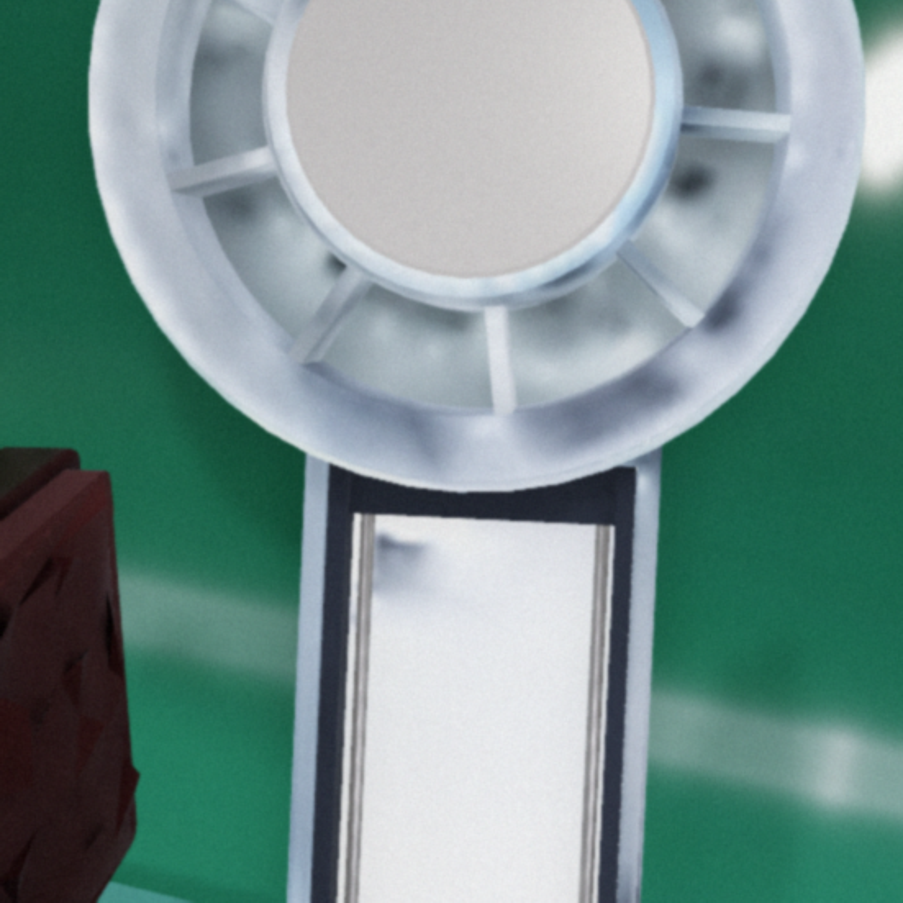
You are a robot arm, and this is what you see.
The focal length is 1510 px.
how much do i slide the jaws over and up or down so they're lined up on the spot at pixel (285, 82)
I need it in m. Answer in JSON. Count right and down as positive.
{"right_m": -0.024, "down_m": -0.028}
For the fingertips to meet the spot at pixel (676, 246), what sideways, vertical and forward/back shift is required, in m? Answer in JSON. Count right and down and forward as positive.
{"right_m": 0.003, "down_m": -0.016, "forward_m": 0.038}
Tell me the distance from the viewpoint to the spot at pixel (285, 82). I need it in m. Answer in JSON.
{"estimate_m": 0.104}
